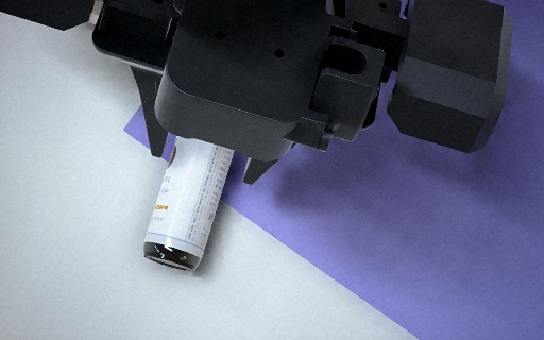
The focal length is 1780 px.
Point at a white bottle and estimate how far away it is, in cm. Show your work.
Position in the image: (176, 218)
Opposite edges: (158, 195), (215, 212)
Size in pixels = sqrt((215 - 158)^2 + (212 - 195)^2) = 59 px
True size: about 2.4 cm
Distance from the camera = focal length * true size / size in pixels = 1780 * 2.4 / 59 = 72.4 cm
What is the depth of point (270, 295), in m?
0.726
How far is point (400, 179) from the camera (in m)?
0.741
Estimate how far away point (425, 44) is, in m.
0.625
